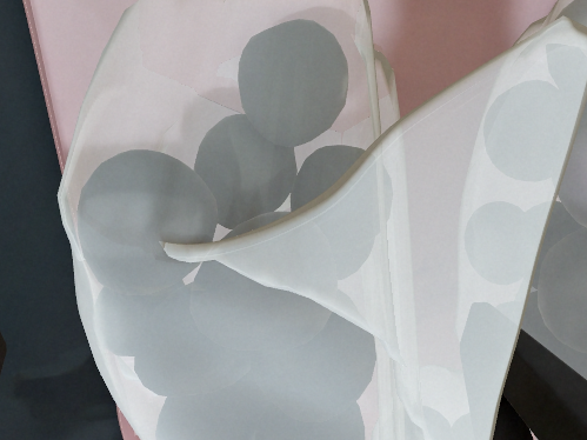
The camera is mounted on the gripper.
is the camera less than 11 cm away from the filled bag at [206, 272]
yes

What is the depth value of the point at [559, 415]?
7.3 cm

Depth check: is the point at [569, 415] in front of the point at [525, 430] from the camera's point of view?
yes

Camera distance of the point at [545, 422]?
7.7 cm

The point at [542, 372] is how far from the camera?
7.9 cm

Based on this photo, what's the distance between the filled bag at [206, 272] and the point at [542, 372]?
5.1 cm

